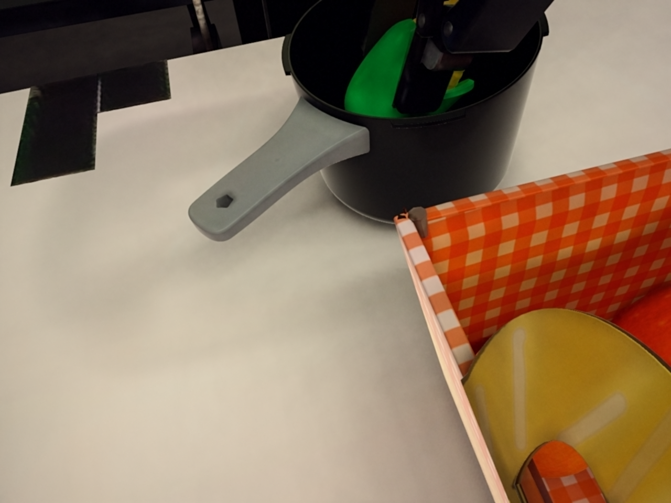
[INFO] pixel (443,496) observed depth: 19 cm
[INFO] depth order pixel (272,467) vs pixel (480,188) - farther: pixel (480,188)
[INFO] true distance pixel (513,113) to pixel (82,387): 23 cm
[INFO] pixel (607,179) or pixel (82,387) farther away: pixel (82,387)
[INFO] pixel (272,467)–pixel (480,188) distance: 16 cm
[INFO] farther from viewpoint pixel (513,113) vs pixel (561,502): pixel (513,113)
